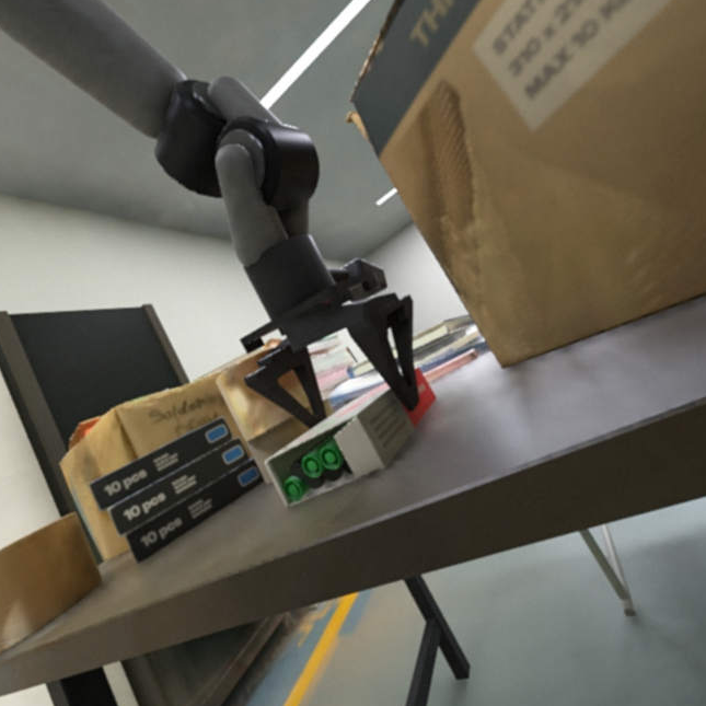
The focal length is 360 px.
point (492, 326) → the tape roll at (67, 566) length (m)	0.42
farther item, point (94, 407) vs the tape roll at (67, 566)	point (94, 407)
point (466, 25) depth value (m)	0.21
depth reading for point (490, 687) (m)	0.97
closer: point (699, 128) or point (643, 645)	point (699, 128)
viewer distance to point (492, 326) (m)	0.28
camera-to-point (265, 112) distance (m)	0.23
measured distance point (265, 112) to point (94, 407) (m)	1.58
